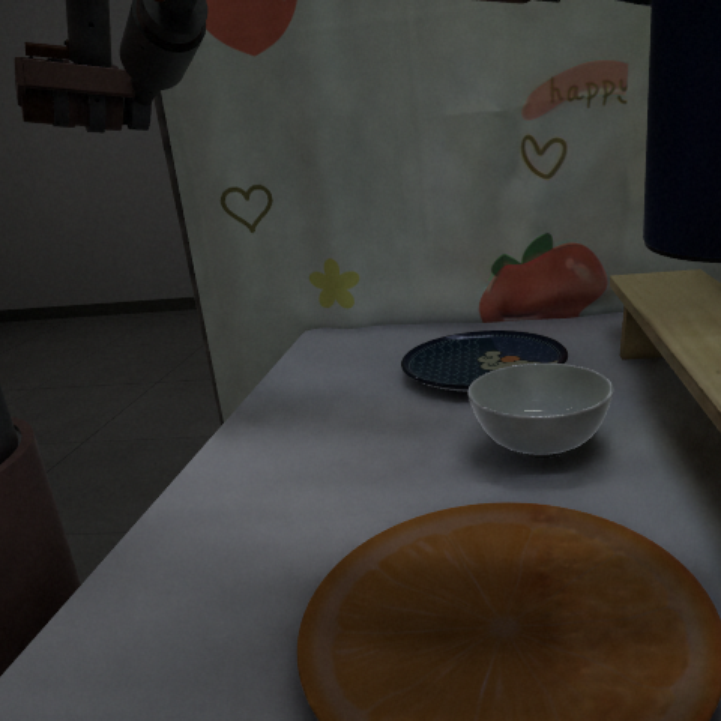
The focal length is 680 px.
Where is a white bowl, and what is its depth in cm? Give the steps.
Position in the image: (520, 419)
Edge pixels: (473, 410), (606, 410)
Size in pixels = 606 − 473 = 133 px
Physical size ≈ 9.8 cm
Distance = focal length × physical size / size in pixels = 680 × 9.8 / 133 = 50.1 cm
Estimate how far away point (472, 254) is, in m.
0.853
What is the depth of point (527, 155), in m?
0.813
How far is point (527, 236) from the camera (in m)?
0.845
